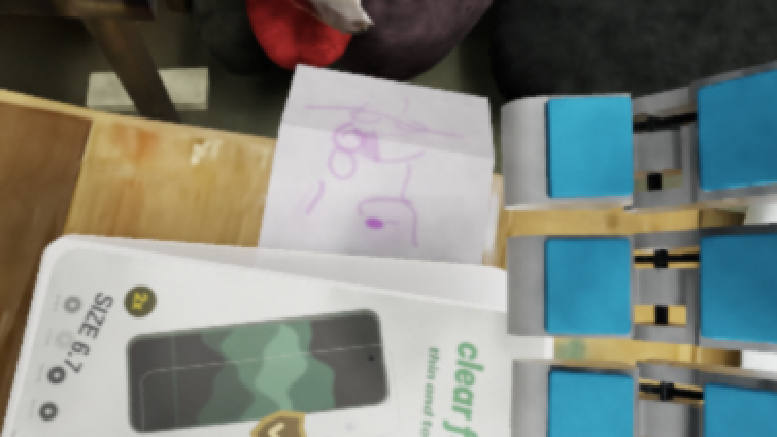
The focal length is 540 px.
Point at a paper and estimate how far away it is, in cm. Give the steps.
Pixel: (423, 174)
Endpoints: (274, 155), (490, 191)
Span in the image = √((490 − 274)² + (191 − 155)²) = 219 px
Actual span ≈ 8.2 cm
Depth = focal length × actual span / span in the image = 540 × 8.2 / 219 = 20.2 cm
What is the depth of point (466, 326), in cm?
18.2
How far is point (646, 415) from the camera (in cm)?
13.1
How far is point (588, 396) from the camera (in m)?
0.126
